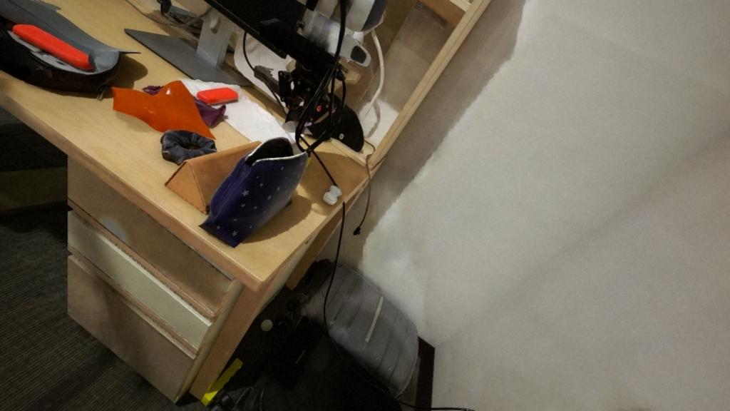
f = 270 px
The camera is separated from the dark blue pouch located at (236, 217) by 35.6 cm.
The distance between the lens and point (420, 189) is 108.8 cm.
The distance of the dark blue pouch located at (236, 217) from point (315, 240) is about 80.2 cm.
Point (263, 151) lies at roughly 40.0 cm from the camera.
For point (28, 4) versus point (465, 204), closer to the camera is point (28, 4).
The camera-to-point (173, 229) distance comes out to 37.5 cm.
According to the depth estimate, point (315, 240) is 114.6 cm from the camera.
